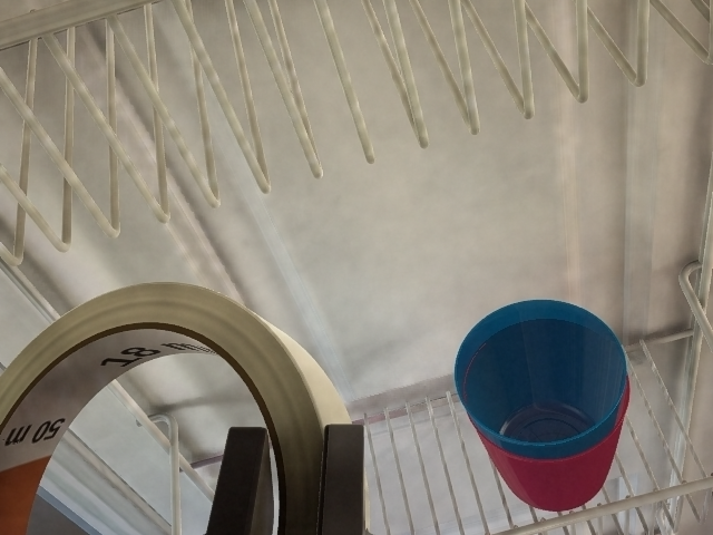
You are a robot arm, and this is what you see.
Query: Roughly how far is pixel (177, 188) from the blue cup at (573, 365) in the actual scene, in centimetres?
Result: 21.7 centimetres
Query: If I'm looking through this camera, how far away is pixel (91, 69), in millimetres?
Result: 315 millimetres
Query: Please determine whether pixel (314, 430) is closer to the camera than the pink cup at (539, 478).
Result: yep
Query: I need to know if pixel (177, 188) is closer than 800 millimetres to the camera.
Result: yep
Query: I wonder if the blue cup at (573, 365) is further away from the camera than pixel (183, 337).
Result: yep
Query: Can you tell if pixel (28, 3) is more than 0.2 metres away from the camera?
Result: yep
